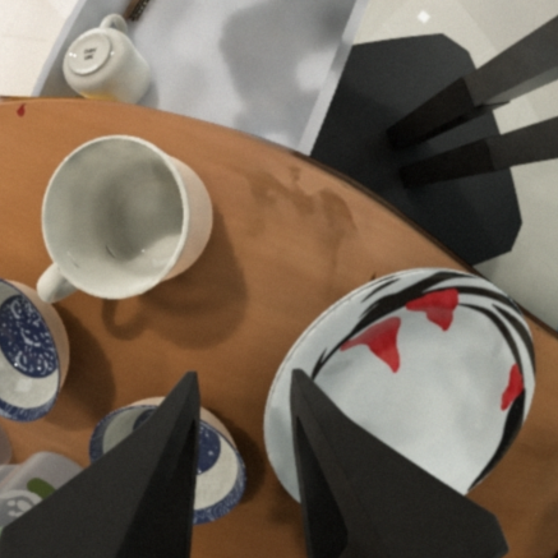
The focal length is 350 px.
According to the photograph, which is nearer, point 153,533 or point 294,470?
point 153,533

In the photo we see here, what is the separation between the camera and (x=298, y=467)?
0.306 feet

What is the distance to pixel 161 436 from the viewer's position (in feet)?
0.21

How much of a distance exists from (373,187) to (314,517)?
772mm

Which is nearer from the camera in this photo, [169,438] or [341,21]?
[169,438]

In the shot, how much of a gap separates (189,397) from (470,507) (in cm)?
6.9

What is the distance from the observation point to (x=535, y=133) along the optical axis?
1.049 ft

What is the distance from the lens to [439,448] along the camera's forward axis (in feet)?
0.89

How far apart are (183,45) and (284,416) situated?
0.43 meters

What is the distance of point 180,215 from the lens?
0.788 ft

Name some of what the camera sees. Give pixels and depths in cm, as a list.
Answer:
- white mug (132, 203): 23.6 cm

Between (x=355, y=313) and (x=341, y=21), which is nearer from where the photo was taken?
(x=355, y=313)

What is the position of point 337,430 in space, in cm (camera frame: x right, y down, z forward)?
(1.3, 3.1, 6.8)

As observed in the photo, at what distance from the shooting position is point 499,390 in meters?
0.25

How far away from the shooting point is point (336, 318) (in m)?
0.22

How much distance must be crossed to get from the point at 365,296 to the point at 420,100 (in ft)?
2.45

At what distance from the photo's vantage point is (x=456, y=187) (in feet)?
2.56

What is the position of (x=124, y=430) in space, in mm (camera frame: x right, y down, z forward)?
(-123, 125, 249)
